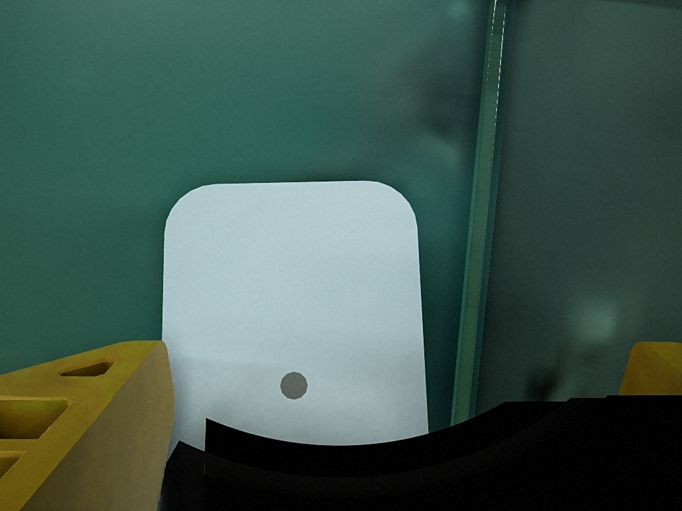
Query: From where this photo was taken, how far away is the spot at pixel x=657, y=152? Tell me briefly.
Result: Depth: 160 mm.
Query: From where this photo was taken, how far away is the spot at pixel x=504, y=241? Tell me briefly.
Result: Depth: 161 mm.
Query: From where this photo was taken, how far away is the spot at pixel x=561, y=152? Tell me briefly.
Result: Depth: 159 mm.
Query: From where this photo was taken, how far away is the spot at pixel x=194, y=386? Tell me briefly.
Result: Depth: 120 mm.
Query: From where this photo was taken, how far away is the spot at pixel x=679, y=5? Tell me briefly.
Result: Depth: 157 mm.
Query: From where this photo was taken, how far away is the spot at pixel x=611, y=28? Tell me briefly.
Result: Depth: 157 mm.
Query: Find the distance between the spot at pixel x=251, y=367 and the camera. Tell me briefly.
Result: Close to 121 mm.
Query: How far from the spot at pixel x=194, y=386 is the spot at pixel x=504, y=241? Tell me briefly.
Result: It comes to 75 mm.
